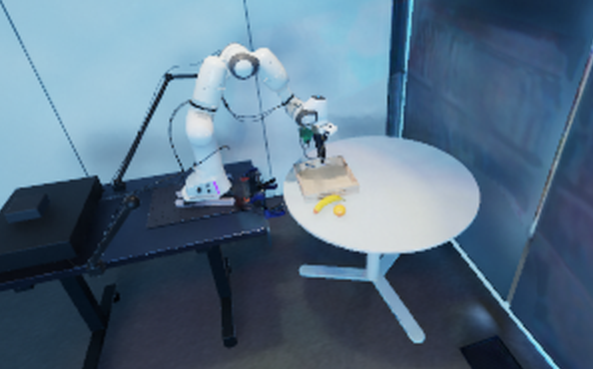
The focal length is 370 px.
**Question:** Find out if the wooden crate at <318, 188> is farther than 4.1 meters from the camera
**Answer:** no

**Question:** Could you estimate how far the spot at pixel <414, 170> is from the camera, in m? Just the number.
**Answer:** 1.96

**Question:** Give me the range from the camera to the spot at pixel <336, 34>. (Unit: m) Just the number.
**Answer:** 2.46

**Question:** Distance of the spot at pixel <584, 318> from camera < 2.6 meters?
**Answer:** yes

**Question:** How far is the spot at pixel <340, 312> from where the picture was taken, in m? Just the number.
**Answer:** 2.17

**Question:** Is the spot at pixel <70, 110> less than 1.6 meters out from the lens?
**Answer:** no

